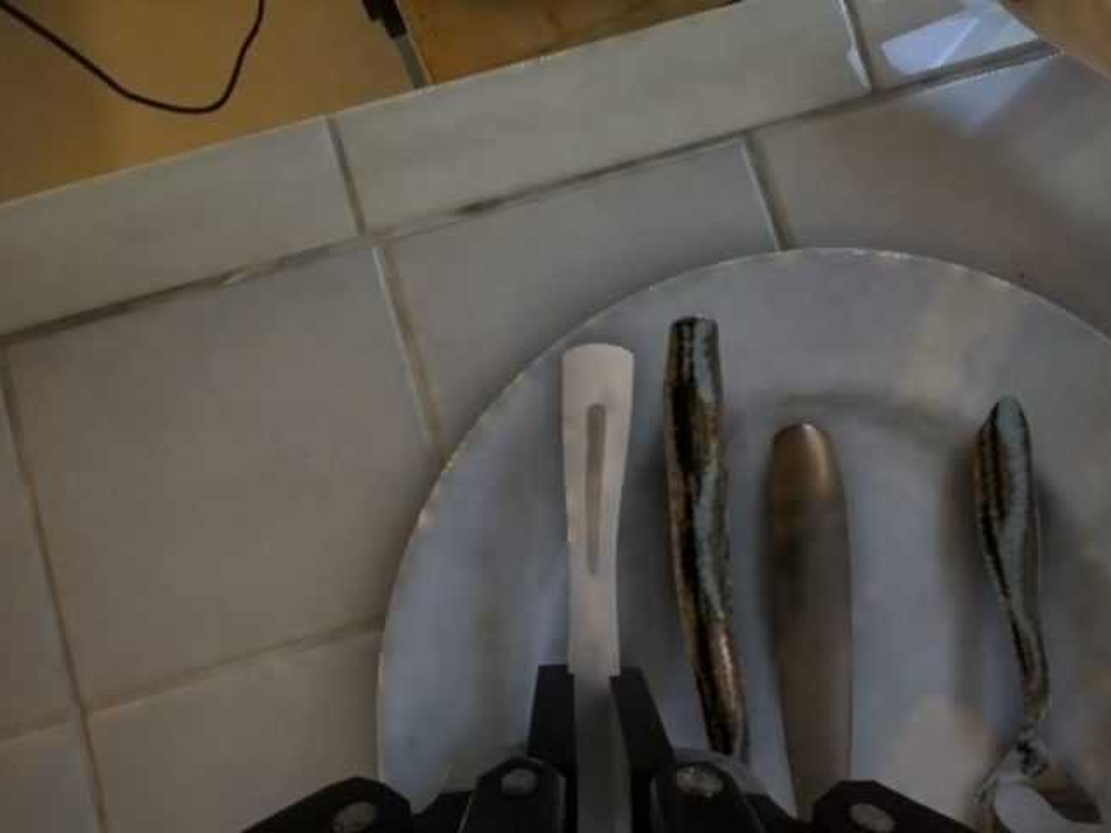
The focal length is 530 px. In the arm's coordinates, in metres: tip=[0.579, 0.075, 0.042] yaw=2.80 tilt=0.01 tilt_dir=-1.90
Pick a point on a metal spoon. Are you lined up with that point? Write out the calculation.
Metal spoon: at (1004, 452)
Where the gripper would land: (587, 670)
Gap right in the image ~ 0.103 m
Gap up in the image ~ 0.055 m
Image right, in the arm's axes = (cos(yaw), sin(yaw)) = (cos(2.80), sin(2.80)) = (-0.942, 0.335)
Image up, in the arm's axes = (-sin(yaw), cos(yaw)) = (-0.335, -0.942)
Move = gap right * image right + gap up * image up = 0.103 * (-0.942, 0.335) + 0.055 * (-0.335, -0.942) = (-0.115, -0.017) m
Target = tip + move = (0.579, 0.075) + (-0.115, -0.017) = (0.464, 0.058) m
Distance to move = sqrt((-0.115)**2 + (-0.017)**2) = 0.116 m
Lined up (within 0.02 m)? 0.116 >= 0.02, so no
